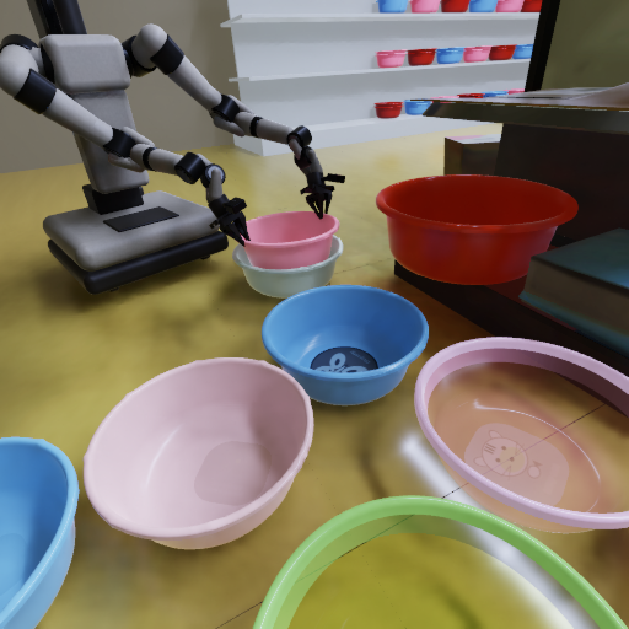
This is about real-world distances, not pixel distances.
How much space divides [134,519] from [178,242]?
908 millimetres

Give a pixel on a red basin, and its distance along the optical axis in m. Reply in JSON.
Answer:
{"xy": [429, 235], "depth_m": 0.903}

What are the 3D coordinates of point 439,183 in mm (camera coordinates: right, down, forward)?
(387, -406, 1208)

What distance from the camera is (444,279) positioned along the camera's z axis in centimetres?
95.4

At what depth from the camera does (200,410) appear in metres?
0.78

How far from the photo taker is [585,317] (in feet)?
2.52

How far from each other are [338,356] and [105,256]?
0.76 m

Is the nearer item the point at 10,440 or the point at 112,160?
the point at 10,440

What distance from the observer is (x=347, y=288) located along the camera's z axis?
0.97m

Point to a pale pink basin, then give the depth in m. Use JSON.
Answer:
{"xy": [234, 468], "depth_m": 0.687}

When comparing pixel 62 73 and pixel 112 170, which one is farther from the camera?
pixel 112 170

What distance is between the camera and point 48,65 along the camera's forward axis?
3.358 feet

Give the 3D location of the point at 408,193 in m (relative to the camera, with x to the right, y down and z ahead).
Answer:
(0.286, -0.368, 1.186)

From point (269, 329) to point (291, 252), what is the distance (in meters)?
0.32

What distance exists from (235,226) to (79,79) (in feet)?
1.92

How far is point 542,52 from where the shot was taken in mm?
1129

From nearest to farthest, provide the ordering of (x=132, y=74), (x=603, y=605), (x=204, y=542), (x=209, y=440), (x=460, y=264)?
(x=603, y=605)
(x=204, y=542)
(x=209, y=440)
(x=460, y=264)
(x=132, y=74)

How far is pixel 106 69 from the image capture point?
3.589ft

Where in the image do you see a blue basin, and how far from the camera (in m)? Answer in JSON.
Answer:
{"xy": [364, 328], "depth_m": 0.991}

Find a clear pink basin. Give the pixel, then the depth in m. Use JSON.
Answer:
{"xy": [569, 467], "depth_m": 0.653}

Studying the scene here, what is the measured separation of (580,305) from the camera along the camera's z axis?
773mm
